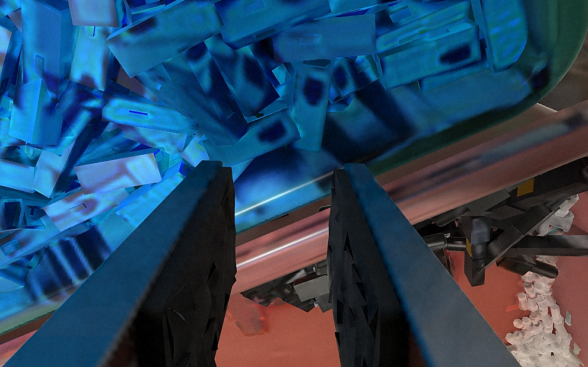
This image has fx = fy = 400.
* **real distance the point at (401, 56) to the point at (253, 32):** 1.6 in
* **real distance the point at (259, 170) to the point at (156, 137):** 1.4 in
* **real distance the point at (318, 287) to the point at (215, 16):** 5.0 in
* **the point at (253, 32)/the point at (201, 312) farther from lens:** The point at (253, 32)
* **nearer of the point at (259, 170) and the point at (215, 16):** The point at (215, 16)
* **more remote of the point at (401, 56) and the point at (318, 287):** The point at (318, 287)
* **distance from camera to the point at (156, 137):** 5.0 in
